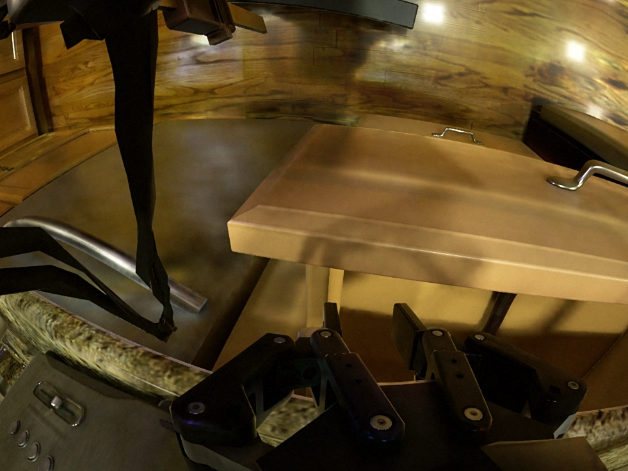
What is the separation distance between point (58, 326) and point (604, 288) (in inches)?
14.46

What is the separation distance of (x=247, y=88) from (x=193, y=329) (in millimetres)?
894

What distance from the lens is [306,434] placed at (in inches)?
2.64

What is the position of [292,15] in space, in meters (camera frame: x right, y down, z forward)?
(-0.064, -0.665, 0.761)

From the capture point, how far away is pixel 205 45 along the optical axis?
0.858 m

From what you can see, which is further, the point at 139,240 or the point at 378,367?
the point at 378,367

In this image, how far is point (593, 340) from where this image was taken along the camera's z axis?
0.267m

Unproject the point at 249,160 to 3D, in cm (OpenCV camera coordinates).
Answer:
(-12.3, -14.4, 57.2)

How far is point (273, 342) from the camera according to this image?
0.110 m

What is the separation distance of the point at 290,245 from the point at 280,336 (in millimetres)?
36

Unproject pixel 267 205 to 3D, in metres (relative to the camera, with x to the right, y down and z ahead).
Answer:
(-0.018, -0.012, 0.121)

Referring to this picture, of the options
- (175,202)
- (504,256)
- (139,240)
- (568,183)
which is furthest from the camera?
(175,202)

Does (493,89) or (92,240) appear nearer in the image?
(92,240)

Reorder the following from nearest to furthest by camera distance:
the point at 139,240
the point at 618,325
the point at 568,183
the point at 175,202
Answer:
the point at 139,240
the point at 568,183
the point at 618,325
the point at 175,202

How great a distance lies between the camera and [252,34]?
0.816 metres

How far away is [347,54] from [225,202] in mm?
655

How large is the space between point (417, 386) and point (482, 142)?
0.709 m

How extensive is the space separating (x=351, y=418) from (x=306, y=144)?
0.524 ft

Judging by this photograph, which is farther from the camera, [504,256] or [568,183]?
[568,183]

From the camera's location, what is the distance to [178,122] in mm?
879

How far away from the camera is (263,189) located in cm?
13.6

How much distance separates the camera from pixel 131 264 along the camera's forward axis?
261 mm

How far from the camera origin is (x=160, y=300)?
8.3 centimetres
